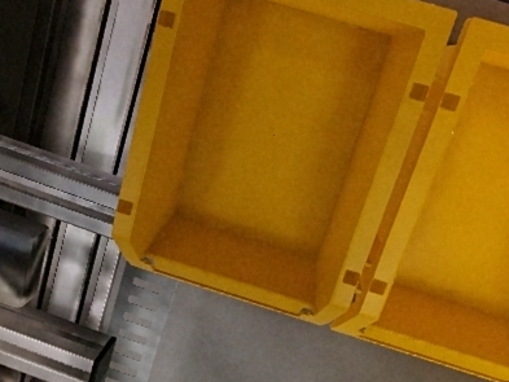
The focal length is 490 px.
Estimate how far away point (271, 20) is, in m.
0.278
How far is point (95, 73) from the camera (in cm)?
31.1
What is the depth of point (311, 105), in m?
0.286
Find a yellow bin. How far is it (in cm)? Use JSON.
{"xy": [244, 161], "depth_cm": 29.9}
